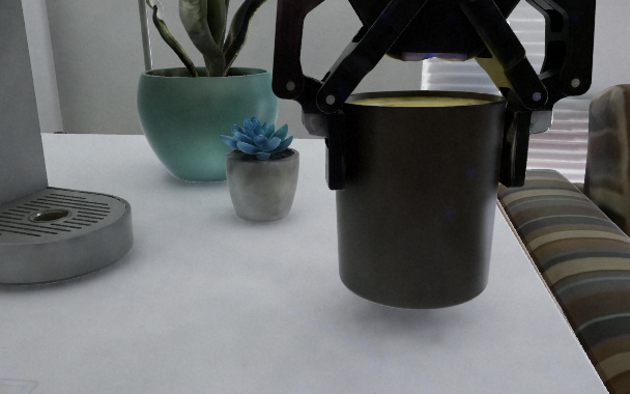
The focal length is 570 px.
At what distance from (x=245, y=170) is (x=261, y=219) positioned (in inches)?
1.72

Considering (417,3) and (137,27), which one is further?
(137,27)

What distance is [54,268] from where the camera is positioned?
35.1cm

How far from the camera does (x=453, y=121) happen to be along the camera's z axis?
0.256m

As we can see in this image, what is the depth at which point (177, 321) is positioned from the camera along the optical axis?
31.5 centimetres

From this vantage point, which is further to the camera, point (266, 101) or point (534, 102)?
point (266, 101)

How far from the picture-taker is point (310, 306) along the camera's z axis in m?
0.332

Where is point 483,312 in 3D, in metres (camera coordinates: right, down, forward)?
(0.096, 0.066, 0.325)

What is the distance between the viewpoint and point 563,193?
2.236ft

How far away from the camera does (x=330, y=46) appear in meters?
1.110

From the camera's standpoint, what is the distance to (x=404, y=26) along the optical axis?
0.815 feet

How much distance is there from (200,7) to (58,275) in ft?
0.904

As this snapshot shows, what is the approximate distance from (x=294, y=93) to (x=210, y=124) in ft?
0.928

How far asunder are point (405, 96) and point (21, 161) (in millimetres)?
289

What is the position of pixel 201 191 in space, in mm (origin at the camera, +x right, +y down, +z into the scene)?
(-108, -5, 545)

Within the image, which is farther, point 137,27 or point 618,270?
point 137,27

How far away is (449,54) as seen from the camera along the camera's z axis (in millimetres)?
260
